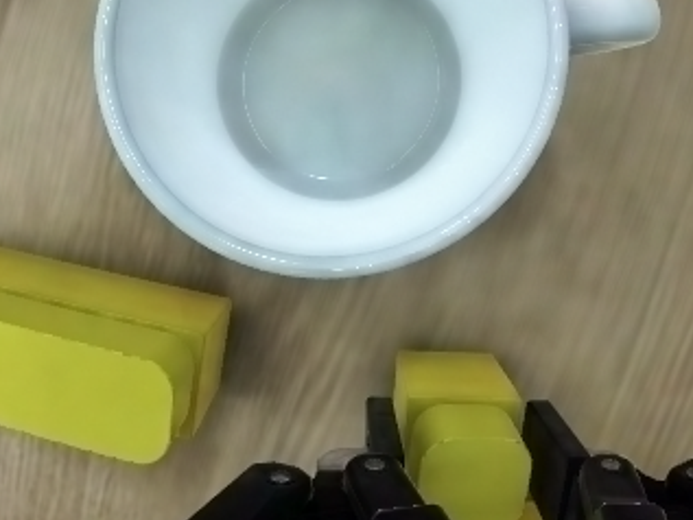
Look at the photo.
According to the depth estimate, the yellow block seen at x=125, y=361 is 0.140 metres from the camera.
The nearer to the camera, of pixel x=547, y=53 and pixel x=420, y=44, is pixel x=547, y=53.
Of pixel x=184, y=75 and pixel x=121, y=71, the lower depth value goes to pixel x=121, y=71.
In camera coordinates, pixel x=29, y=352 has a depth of 0.140 metres.
